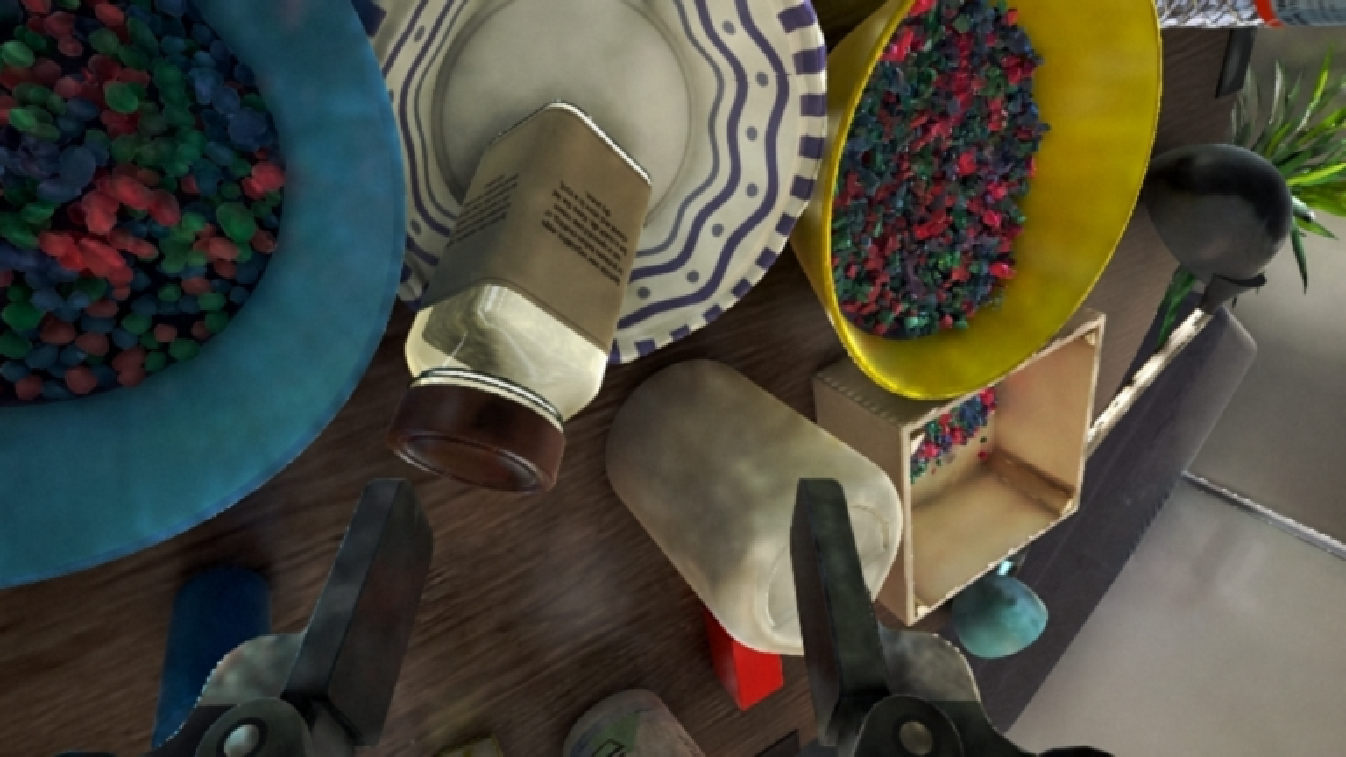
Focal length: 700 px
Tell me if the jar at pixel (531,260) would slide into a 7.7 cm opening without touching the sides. yes
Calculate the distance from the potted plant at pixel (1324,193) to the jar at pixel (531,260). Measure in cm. Straight line: 120.7 cm.
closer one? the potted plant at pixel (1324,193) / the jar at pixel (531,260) The jar, by the look of it.
